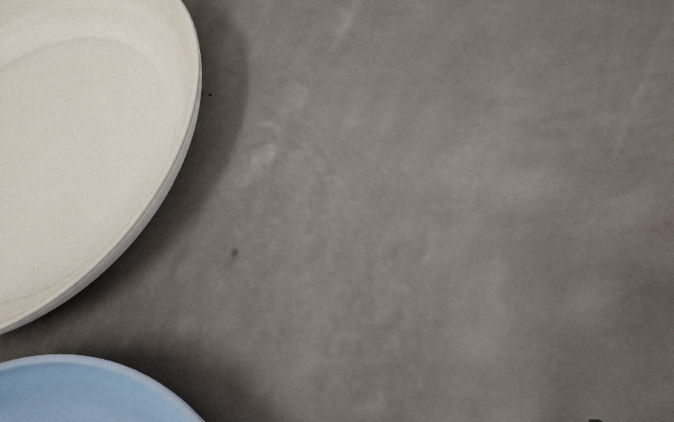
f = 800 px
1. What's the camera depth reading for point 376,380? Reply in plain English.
That's 10.7 in.
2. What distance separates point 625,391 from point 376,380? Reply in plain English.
Straight line: 3.1 in.
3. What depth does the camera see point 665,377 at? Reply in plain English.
It's about 9.6 in away.
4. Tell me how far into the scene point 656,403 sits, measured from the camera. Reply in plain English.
Roughly 9.4 in from the viewpoint.
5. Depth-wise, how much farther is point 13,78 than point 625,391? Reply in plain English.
6.6 in behind.
